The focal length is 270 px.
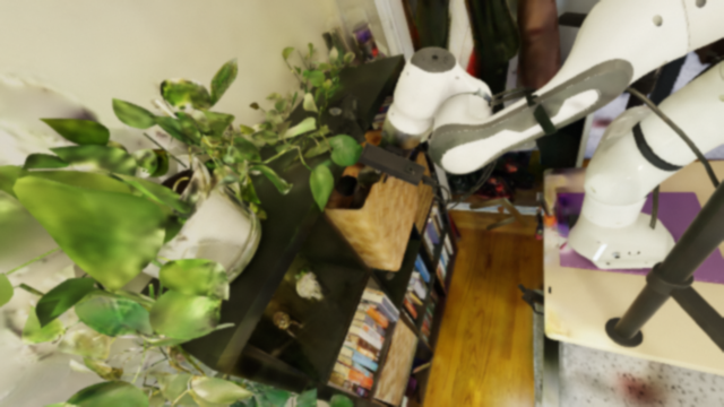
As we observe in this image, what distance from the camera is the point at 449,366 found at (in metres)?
1.578

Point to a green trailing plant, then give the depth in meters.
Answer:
(189, 222), 0.486 meters

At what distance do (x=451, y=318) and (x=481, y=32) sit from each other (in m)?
1.639

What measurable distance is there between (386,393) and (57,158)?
4.025 ft

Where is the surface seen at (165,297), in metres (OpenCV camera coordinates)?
(-0.283, 0.136, 0.389)

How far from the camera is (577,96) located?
0.335 m

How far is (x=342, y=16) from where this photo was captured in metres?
1.354

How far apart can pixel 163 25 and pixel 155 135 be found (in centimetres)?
29.2

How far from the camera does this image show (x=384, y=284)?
1251 mm

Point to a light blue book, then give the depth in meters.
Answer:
(360, 358), 0.929 meters

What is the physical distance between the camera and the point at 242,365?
0.516m

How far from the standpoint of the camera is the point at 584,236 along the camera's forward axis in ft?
2.478

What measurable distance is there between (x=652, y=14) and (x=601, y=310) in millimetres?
715

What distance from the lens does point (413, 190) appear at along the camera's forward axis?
3.139 ft

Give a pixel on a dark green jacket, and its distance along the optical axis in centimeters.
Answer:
(503, 23), 128.5 centimeters

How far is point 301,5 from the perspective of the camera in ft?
3.682

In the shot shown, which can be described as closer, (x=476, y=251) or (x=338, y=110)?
(x=338, y=110)

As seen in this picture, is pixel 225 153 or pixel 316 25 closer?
pixel 225 153

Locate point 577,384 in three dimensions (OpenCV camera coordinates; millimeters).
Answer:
(1053, 887, 1321)

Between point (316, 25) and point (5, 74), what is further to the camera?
point (316, 25)
